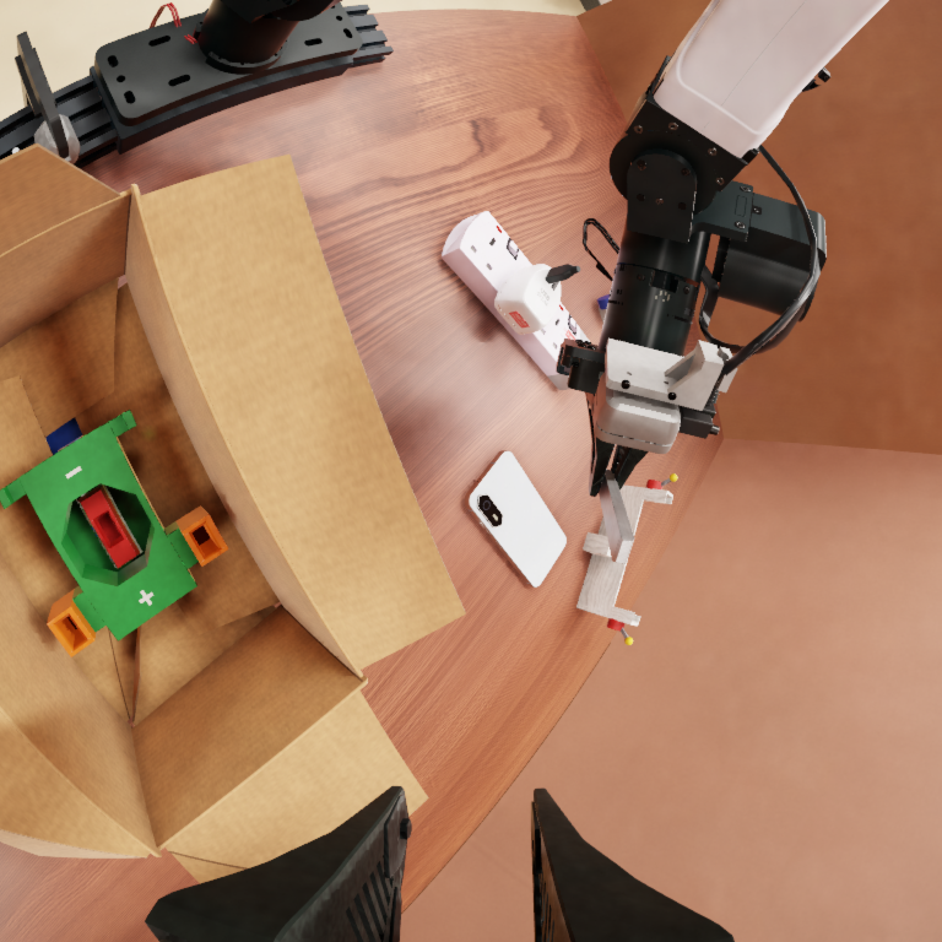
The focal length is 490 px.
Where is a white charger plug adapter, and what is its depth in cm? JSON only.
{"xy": [521, 296], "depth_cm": 39.3}
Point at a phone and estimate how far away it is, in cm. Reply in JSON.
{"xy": [492, 502], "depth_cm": 45.6}
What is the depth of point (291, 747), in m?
0.185
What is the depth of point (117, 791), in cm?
14.4
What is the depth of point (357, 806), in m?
0.173
